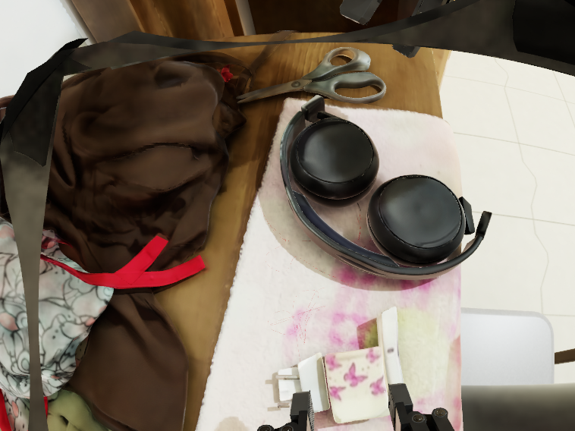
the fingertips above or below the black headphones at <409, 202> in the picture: Below
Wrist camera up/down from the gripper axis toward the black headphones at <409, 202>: Up
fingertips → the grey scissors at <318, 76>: 29.7 cm
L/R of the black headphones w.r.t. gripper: Right
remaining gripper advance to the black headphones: 10.6 cm
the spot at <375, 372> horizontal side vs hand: Right
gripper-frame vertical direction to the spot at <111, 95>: Up
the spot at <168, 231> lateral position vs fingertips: 13.3 cm left
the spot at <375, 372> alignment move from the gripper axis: 2.0 cm right, 1.4 cm down
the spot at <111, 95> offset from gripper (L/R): 18.2 cm left
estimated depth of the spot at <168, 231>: 25.5 cm
